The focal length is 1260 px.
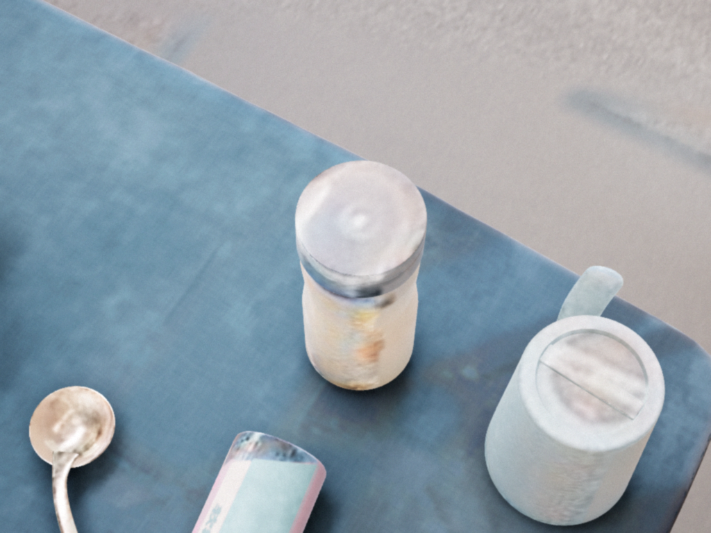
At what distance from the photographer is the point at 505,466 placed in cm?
62.3

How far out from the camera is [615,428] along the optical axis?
0.56 meters

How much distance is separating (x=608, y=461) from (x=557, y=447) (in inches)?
1.00

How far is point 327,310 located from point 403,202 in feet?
0.22

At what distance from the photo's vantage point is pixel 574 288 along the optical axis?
624 mm

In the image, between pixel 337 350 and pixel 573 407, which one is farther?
pixel 337 350

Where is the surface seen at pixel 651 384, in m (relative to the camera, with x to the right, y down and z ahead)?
(0.133, 0.053, 0.567)

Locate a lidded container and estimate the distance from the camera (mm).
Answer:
(539, 454), 579 mm

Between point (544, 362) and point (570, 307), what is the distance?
0.226 ft

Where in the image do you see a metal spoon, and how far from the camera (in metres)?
(69, 428), 0.665 metres

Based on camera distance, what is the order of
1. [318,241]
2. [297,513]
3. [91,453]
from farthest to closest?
[91,453]
[297,513]
[318,241]

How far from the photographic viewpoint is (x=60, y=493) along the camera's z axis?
629 mm

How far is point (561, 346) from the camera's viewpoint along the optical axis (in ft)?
1.90

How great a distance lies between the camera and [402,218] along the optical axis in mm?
560

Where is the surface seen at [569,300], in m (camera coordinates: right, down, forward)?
(0.107, 0.017, 0.631)

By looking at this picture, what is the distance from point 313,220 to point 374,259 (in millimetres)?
33

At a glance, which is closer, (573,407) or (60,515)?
(573,407)

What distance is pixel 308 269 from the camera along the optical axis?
22.38 inches

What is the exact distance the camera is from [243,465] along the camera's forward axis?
0.61m
